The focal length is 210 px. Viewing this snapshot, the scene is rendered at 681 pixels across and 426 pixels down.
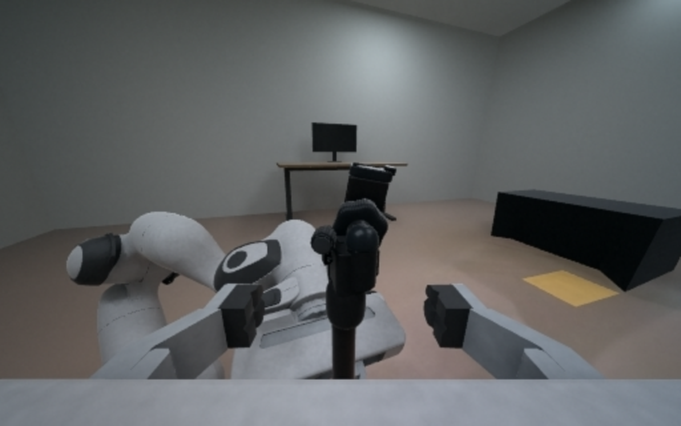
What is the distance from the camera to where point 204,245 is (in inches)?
17.42

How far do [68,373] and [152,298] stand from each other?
80.5 centimetres

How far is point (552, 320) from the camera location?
1.108m

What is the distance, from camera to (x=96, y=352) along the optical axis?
3.009 ft

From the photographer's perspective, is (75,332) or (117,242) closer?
(117,242)

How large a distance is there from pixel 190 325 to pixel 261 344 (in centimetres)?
20.8

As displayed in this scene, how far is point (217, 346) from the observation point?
0.246 ft

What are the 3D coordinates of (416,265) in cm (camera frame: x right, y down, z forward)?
(59.6, 41.0, 164.8)

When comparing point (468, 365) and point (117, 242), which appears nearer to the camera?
point (117, 242)

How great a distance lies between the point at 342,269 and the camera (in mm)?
142

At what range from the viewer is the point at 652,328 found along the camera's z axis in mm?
1060

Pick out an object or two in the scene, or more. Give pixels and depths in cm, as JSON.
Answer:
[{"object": "black stand", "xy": [353, 269], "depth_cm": 14.3}]

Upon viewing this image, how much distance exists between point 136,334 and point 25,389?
590mm

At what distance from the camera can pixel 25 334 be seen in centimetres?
100.3

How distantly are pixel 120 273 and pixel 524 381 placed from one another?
67.2 cm

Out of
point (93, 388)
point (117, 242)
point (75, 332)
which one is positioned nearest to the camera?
point (93, 388)

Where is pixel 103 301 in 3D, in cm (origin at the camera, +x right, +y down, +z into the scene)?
(-53.2, 19.8, 47.4)

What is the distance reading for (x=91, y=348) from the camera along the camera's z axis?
0.936 m
